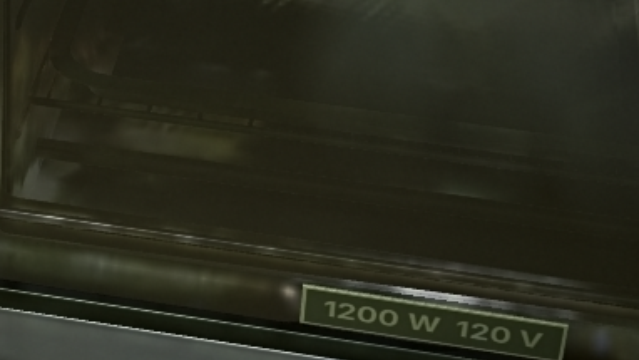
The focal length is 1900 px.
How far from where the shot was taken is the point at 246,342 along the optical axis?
2.301 feet

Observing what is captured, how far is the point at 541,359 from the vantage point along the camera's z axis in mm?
688

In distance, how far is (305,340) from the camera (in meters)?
0.70

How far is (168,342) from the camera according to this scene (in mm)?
706

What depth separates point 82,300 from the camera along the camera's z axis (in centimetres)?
70.1

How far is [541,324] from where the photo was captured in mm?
680

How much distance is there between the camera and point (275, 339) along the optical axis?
699 mm

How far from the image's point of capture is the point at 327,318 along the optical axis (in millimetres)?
691
